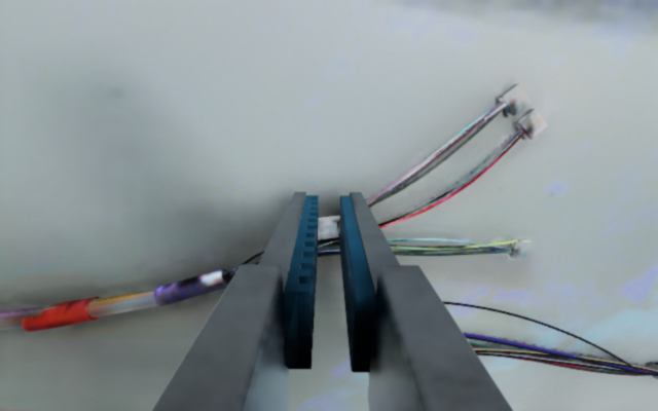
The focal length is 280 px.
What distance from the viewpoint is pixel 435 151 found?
0.096 m

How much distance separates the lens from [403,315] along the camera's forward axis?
0.098ft

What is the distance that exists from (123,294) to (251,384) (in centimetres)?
11.4

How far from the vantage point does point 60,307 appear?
10.6 centimetres

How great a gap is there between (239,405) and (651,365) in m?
0.216

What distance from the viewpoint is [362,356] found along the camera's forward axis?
45 millimetres

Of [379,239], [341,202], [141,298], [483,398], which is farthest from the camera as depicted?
[141,298]

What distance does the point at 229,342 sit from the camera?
26 mm

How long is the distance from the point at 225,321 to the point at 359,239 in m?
0.034

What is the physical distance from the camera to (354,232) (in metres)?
0.062

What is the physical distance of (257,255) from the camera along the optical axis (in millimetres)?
103

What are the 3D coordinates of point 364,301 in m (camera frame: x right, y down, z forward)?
(0.005, 0.014, 0.042)

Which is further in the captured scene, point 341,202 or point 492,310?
point 492,310

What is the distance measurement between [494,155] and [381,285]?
82 mm

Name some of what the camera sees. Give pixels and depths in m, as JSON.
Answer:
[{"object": "single cable", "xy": [107, 305], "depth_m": 0.105}]

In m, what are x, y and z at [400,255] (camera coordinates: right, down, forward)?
(0.028, 0.020, 0.110)

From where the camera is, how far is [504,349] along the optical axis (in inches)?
5.01

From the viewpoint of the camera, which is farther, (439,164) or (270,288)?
(439,164)
